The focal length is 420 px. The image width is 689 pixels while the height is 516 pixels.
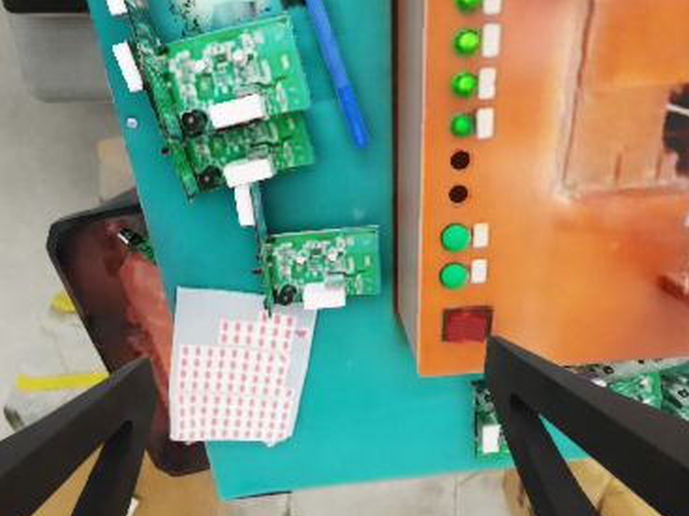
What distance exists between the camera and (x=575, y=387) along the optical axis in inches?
3.33

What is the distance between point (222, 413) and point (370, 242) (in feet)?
0.68

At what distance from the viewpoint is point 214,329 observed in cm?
34.5

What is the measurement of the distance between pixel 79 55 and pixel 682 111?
34.81 inches

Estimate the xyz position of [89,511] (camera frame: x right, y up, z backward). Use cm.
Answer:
(-5.3, -5.0, -9.3)

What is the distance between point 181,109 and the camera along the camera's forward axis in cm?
23.9

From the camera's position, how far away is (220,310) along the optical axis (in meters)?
0.34

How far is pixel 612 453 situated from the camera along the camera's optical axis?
75mm

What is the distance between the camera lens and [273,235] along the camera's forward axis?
0.30m

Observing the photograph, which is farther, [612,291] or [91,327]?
[91,327]

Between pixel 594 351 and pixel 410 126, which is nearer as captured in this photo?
pixel 410 126

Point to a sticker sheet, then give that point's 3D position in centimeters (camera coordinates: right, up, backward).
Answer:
(237,374), at (-9.2, -9.2, -36.8)

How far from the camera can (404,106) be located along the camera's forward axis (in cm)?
25.3

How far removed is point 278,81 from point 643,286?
0.26 metres

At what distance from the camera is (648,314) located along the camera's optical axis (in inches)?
10.90

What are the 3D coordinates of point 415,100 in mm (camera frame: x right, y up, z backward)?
(39, 92, -224)

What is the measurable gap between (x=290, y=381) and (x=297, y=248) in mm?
133

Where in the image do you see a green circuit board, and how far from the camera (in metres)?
(342, 256), 0.310 metres

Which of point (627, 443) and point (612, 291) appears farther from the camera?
point (612, 291)
